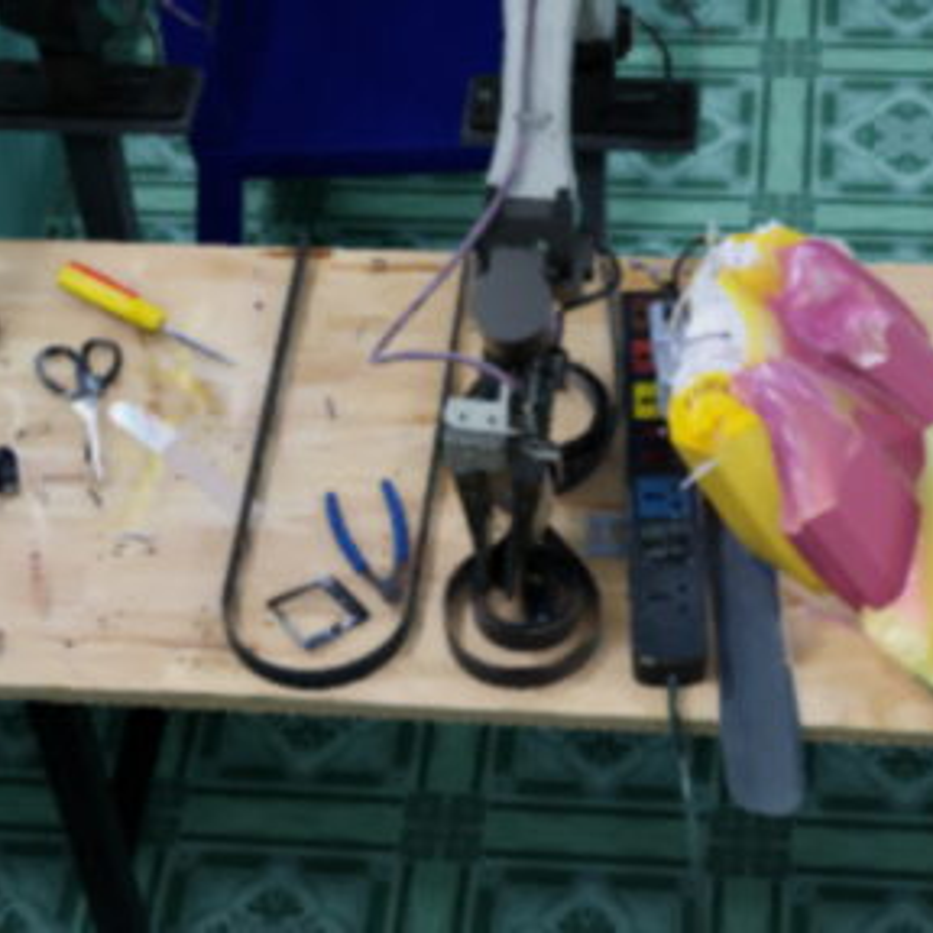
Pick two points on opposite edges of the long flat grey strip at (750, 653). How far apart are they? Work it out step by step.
True size ≈ 5.2 cm
Opposite edges: (716, 656), (787, 651)
Size in the image = √((787 − 716)² + (656 − 651)²) = 71 px
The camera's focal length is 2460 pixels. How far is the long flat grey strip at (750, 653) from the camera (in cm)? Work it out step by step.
Depth = focal length × true size ÷ size in the image = 2460 × 5.2 ÷ 71 = 180.2 cm
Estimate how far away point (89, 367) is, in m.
2.025
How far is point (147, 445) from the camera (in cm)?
197.1
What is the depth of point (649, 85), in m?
2.203
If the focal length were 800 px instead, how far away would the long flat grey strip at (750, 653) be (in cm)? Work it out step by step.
Depth = focal length × true size ÷ size in the image = 800 × 5.2 ÷ 71 = 58.6 cm
